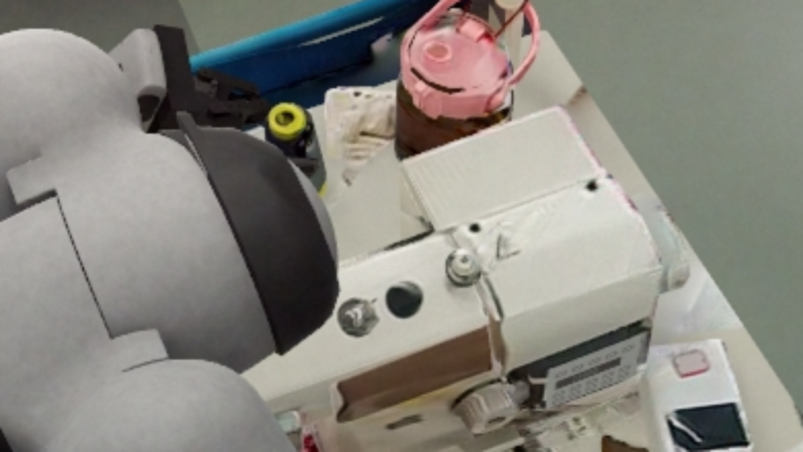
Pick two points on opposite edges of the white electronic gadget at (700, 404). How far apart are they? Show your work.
Real size ~ 6.9 cm
Opposite edges: (653, 414), (739, 396)
Size in pixels = sqrt((739 - 653)**2 + (414 - 396)**2) = 88 px
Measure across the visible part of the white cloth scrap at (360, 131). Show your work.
Real size ~ 7.8 cm
Opposite edges: (360, 86), (360, 165)
Size in pixels = 165 - 86 = 79 px
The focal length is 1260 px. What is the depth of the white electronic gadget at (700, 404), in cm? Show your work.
Distance from the camera = focal length * real size / size in pixels = 1260 * 6.9 / 88 = 98.8 cm
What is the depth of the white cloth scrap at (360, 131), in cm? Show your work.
Distance from the camera = focal length * real size / size in pixels = 1260 * 7.8 / 79 = 124.4 cm
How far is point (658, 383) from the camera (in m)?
1.011
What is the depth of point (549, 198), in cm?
91.9
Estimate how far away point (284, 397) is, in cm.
84.8
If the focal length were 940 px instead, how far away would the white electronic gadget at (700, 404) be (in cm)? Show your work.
Distance from the camera = focal length * real size / size in pixels = 940 * 6.9 / 88 = 73.7 cm
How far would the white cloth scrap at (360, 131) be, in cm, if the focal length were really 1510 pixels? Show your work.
Distance from the camera = focal length * real size / size in pixels = 1510 * 7.8 / 79 = 149.1 cm
